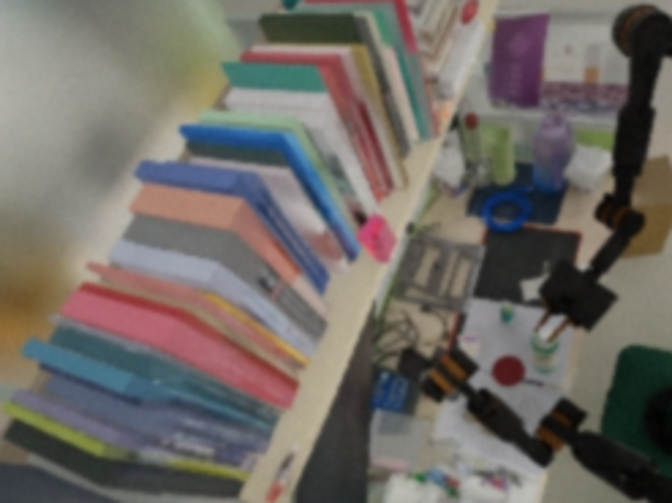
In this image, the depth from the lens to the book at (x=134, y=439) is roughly 0.500 m.
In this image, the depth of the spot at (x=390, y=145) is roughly 0.790 m.
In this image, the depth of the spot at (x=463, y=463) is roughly 0.932 m.
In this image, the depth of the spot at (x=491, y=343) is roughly 1.094 m.
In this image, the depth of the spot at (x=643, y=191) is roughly 1.574 m.
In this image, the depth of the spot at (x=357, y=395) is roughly 0.925 m.
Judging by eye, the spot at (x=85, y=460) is 0.508 m from the camera.
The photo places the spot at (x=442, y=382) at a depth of 0.663 m.
